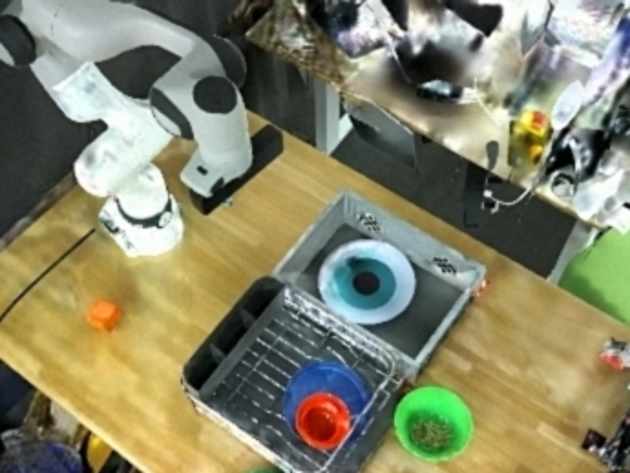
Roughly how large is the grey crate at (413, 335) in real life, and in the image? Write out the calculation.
Actual span ≈ 39.6 cm
Edges: (308, 228), (450, 330)
Span in the image = √((450 − 308)² + (330 − 228)²) = 175 px
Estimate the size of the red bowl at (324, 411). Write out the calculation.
Actual span ≈ 11.2 cm
Edges: (323, 393), (323, 448)
Span in the image = 448 − 393 = 55 px
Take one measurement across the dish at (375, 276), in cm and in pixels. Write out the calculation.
Actual span ≈ 22.3 cm
Edges: (325, 260), (408, 302)
Span in the image = √((408 − 325)² + (302 − 260)²) = 93 px
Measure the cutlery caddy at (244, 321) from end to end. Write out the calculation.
Actual span ≈ 31.6 cm
Edges: (188, 390), (279, 280)
Span in the image = √((279 − 188)² + (390 − 280)²) = 143 px
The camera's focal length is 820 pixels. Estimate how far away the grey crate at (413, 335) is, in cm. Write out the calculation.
Depth = focal length × actual span ÷ span in the image = 820 × 39.6 ÷ 175 = 185.6 cm
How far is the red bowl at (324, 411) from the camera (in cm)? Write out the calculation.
Depth = focal length × actual span ÷ span in the image = 820 × 11.2 ÷ 55 = 167.0 cm
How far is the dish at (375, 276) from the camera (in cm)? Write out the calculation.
Depth = focal length × actual span ÷ span in the image = 820 × 22.3 ÷ 93 = 196.6 cm
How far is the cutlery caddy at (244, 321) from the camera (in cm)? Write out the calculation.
Depth = focal length × actual span ÷ span in the image = 820 × 31.6 ÷ 143 = 181.2 cm
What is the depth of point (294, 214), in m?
2.06
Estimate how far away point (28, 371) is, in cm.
188.2
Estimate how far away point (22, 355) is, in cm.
190.4
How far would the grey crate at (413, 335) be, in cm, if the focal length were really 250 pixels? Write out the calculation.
Depth = focal length × actual span ÷ span in the image = 250 × 39.6 ÷ 175 = 56.6 cm
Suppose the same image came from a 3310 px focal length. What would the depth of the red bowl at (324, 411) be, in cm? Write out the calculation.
Depth = focal length × actual span ÷ span in the image = 3310 × 11.2 ÷ 55 = 674.0 cm
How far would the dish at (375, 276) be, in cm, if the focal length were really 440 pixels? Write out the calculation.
Depth = focal length × actual span ÷ span in the image = 440 × 22.3 ÷ 93 = 105.5 cm
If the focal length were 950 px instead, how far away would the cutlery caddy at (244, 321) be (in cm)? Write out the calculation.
Depth = focal length × actual span ÷ span in the image = 950 × 31.6 ÷ 143 = 209.9 cm
